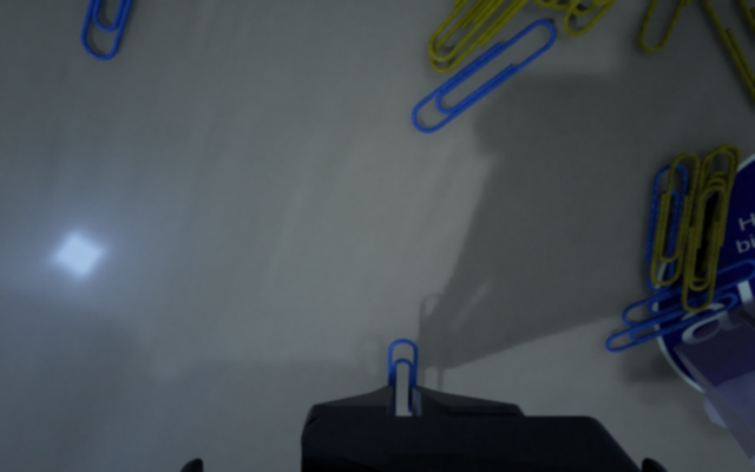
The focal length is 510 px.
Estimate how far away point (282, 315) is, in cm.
20.0
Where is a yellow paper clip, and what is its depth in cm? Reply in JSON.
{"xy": [729, 175], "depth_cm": 16.8}
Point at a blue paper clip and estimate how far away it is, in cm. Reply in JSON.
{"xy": [413, 368], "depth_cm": 18.9}
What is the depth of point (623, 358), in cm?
20.7
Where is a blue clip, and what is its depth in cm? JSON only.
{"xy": [496, 80], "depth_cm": 15.8}
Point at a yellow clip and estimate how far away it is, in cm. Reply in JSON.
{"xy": [729, 41], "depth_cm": 15.2}
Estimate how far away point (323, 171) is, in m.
0.174
